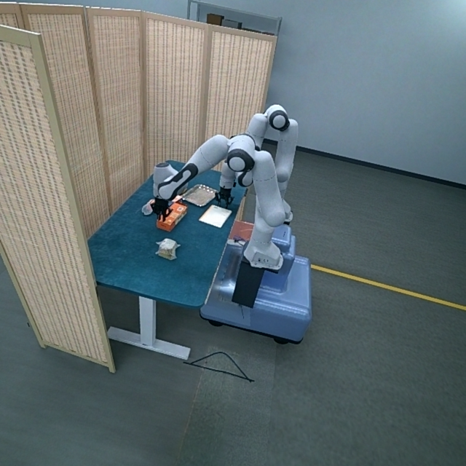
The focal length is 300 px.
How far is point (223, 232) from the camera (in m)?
1.860
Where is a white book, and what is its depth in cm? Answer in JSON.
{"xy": [210, 218], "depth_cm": 195.3}
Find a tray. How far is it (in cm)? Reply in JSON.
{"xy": [197, 196], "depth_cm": 214.3}
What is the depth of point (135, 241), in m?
1.669
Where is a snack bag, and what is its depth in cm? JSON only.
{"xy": [164, 247], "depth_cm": 158.4}
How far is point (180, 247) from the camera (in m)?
1.692
